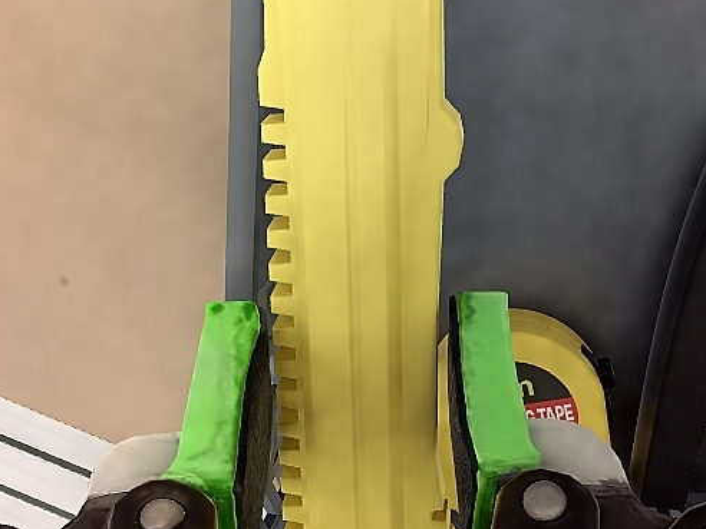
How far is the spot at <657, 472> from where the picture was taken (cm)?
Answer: Approximately 28.7 cm.
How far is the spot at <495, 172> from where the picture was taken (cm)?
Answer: Approximately 29.7 cm.
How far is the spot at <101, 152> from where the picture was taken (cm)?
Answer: Approximately 32.0 cm.
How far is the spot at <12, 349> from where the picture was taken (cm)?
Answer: Approximately 35.1 cm.
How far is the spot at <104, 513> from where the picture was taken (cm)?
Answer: Approximately 12.1 cm.
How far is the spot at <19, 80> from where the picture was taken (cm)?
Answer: Approximately 31.7 cm.
